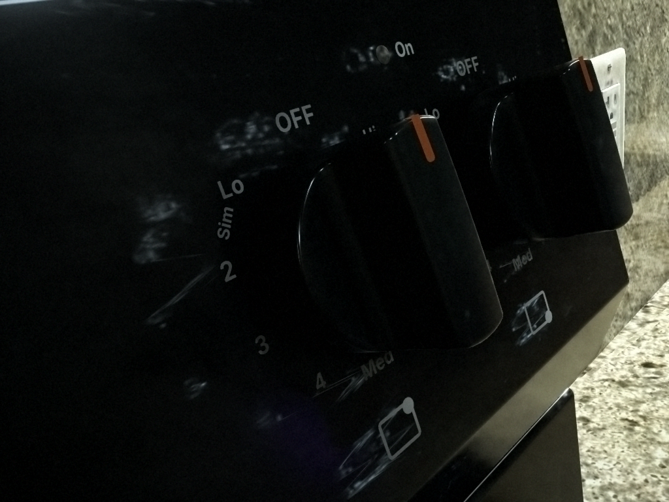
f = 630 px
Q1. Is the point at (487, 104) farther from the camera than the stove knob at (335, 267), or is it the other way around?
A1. The point at (487, 104) is more distant.

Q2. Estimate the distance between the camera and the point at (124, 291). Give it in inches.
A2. Looks like 4.7 inches.

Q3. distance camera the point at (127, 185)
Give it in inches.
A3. Maybe 4.8 inches.

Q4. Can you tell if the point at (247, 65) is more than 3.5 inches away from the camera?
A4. Yes

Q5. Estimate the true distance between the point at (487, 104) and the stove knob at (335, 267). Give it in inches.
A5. I'd say 3.1 inches.

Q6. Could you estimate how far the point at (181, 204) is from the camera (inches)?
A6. Close to 5.0 inches.

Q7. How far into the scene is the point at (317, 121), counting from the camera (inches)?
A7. 6.0 inches or so.

